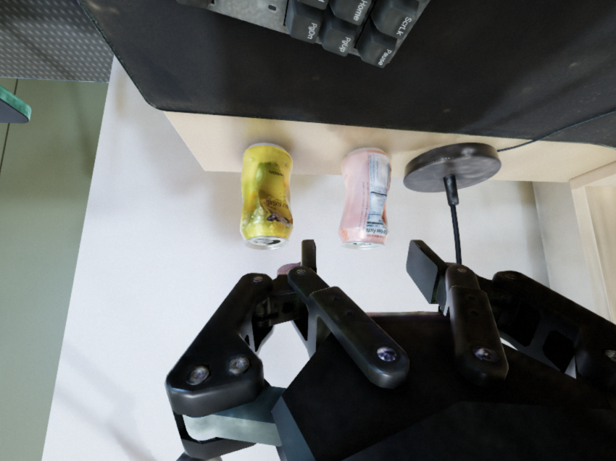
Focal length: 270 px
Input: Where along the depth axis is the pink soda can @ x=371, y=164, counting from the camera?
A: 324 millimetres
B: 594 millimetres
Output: A: 324 millimetres
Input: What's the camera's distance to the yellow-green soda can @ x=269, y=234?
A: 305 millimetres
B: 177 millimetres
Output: A: 305 millimetres
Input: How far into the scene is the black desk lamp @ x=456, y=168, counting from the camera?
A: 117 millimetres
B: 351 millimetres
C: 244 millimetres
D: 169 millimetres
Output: B: 351 millimetres
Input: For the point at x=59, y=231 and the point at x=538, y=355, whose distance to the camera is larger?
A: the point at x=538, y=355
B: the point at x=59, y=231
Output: B: the point at x=59, y=231
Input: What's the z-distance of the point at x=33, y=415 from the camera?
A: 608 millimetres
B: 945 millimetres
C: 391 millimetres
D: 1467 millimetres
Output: B: 945 millimetres
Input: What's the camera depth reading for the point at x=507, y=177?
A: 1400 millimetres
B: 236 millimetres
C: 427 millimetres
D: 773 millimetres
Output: C: 427 millimetres
